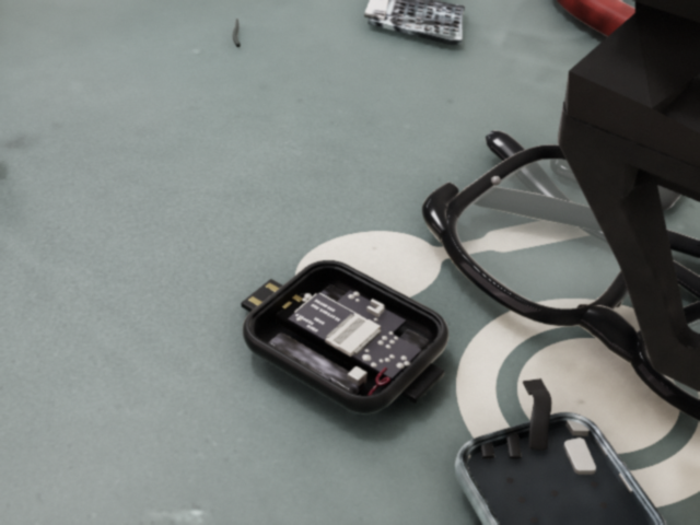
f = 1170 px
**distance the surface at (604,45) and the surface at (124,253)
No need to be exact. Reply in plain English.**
Best guess: 17 centimeters.

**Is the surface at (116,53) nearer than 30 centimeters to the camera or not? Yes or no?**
no

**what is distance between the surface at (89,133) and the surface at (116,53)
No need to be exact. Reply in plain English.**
I get 5 centimeters.

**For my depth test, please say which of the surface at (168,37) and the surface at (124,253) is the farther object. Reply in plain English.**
The surface at (168,37) is farther.

